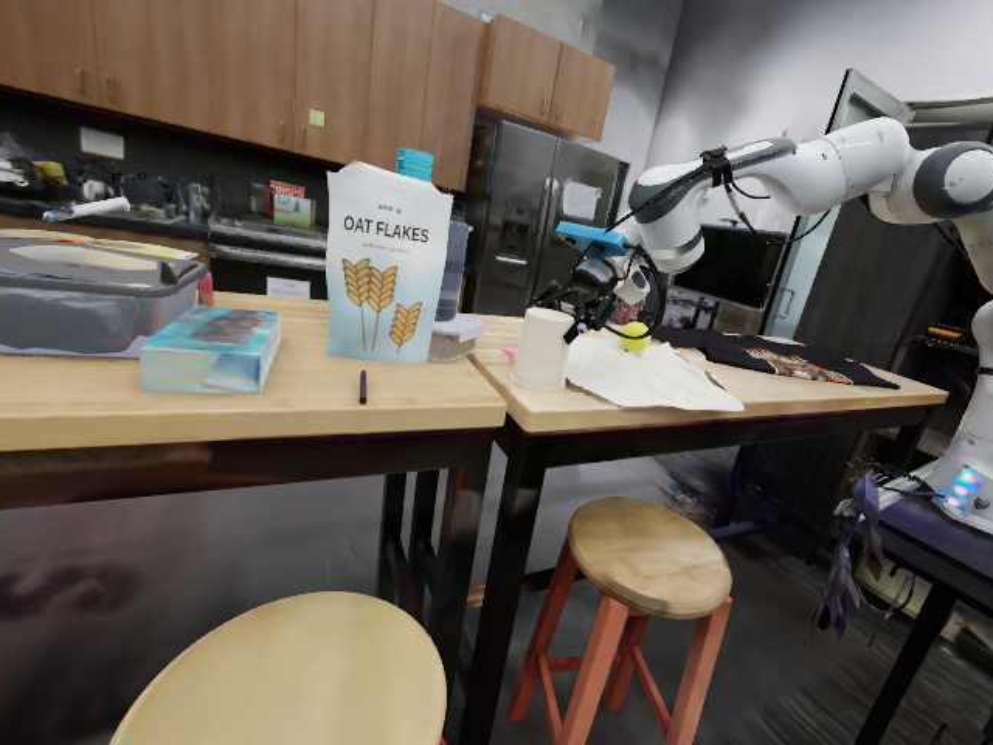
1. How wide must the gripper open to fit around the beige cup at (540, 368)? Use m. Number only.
0.087
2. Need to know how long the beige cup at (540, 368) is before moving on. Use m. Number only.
0.136
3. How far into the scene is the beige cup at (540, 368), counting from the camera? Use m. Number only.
0.739
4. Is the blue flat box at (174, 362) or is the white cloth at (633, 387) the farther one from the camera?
white cloth
